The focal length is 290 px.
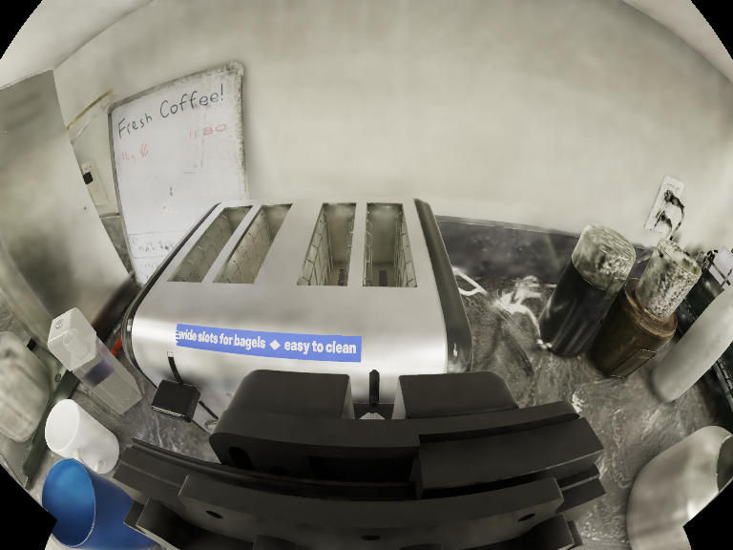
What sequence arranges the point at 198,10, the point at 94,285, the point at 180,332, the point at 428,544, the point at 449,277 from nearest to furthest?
the point at 428,544, the point at 180,332, the point at 449,277, the point at 198,10, the point at 94,285

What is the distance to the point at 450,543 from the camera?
0.027m

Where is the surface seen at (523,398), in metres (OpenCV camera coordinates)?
(0.197, 0.155, 0.309)

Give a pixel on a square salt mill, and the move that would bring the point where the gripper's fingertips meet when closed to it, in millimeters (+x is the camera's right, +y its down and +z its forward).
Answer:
(121,388), offset (-318, 67, 117)

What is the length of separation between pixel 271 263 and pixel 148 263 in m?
0.400

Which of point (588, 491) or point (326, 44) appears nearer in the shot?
point (588, 491)

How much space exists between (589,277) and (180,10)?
0.676 m

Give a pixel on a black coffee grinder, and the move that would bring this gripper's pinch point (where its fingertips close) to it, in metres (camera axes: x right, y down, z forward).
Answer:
(574, 304), offset (0.263, -0.042, 0.161)

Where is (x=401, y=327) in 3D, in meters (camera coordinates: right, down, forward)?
(0.020, 0.030, 0.169)

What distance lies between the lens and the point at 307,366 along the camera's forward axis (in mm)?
162

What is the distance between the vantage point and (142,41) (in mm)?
269

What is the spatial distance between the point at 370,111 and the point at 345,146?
6.3 cm

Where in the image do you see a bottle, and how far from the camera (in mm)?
(669, 373), 244 mm

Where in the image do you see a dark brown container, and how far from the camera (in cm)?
[617, 344], 28.3 cm

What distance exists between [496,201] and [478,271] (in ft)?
0.416

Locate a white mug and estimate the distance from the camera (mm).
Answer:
[103, 454], 200 mm

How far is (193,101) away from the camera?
0.326 m

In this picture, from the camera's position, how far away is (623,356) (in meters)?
0.278

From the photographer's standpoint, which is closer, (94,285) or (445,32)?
(445,32)

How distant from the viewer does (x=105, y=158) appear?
16.31 inches

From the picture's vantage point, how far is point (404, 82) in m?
0.320

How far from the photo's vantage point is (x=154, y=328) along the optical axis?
167mm
